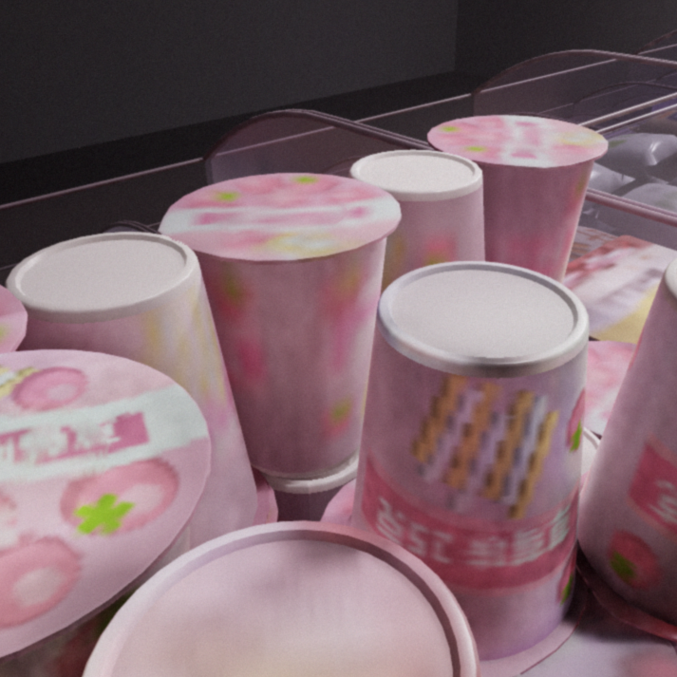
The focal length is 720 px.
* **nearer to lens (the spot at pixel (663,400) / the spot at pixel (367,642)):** the spot at pixel (367,642)
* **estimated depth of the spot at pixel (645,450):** 168 mm
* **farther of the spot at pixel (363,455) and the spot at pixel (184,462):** the spot at pixel (363,455)
